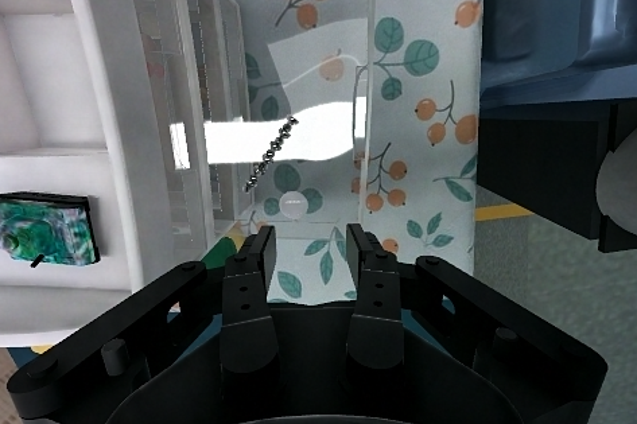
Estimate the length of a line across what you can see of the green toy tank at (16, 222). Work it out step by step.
Real size ≈ 3.6 cm
Edges: (13, 259), (19, 191)
Size in pixels = √((19 - 13)² + (259 - 191)²) = 68 px
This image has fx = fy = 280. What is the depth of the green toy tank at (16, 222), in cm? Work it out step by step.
Distance from the camera = focal length · real size / size in pixels = 280 · 3.6 / 68 = 14.8 cm
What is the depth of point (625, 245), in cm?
33.2
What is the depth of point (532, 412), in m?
0.06
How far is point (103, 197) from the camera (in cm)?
15.2
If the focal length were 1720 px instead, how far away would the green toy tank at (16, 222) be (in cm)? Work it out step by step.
Distance from the camera = focal length · real size / size in pixels = 1720 · 3.6 / 68 = 91.1 cm
